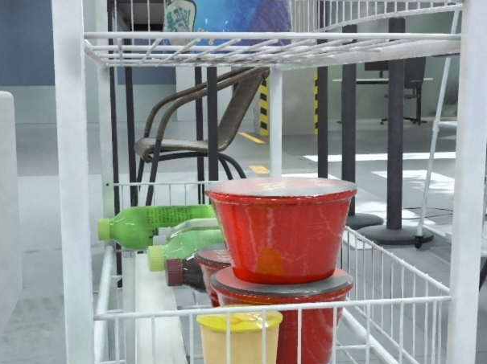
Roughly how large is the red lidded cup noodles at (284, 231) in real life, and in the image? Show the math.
True size: about 9.8 cm
Edge pixels: (222, 231), (343, 231)
Apparent size = 343 - 222 = 121 px
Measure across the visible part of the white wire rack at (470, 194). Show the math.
True size: about 26.5 cm
Edge pixels: (61, 231), (481, 231)
Apparent size = 481 - 61 = 420 px
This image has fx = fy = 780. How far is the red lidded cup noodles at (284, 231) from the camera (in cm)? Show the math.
Depth = focal length * true size / apparent size = 780 * 9.8 / 121 = 63.2 cm
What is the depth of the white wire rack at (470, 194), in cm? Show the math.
Depth = focal length * true size / apparent size = 780 * 26.5 / 420 = 49.2 cm
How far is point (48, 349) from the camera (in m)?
1.855
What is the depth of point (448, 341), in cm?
53.3
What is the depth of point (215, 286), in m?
0.641
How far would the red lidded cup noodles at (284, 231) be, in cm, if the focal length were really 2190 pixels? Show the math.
Depth = focal length * true size / apparent size = 2190 * 9.8 / 121 = 177.4 cm
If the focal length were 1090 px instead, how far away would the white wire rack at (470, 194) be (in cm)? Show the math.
Depth = focal length * true size / apparent size = 1090 * 26.5 / 420 = 68.8 cm
